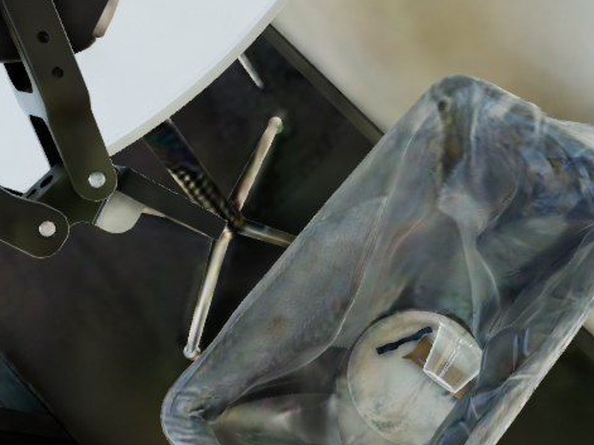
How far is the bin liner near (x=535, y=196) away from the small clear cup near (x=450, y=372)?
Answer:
32.4 cm
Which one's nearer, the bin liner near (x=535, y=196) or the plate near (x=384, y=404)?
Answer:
the bin liner
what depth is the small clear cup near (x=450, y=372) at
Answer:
96.3 cm
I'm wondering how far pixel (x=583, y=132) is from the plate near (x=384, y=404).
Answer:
50.9 cm
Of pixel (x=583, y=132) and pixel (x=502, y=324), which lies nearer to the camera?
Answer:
pixel (x=583, y=132)
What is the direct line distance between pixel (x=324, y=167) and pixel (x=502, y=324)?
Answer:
74.1 cm
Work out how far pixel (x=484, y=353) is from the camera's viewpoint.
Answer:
66.7 cm
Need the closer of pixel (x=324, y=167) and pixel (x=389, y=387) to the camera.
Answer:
pixel (x=389, y=387)
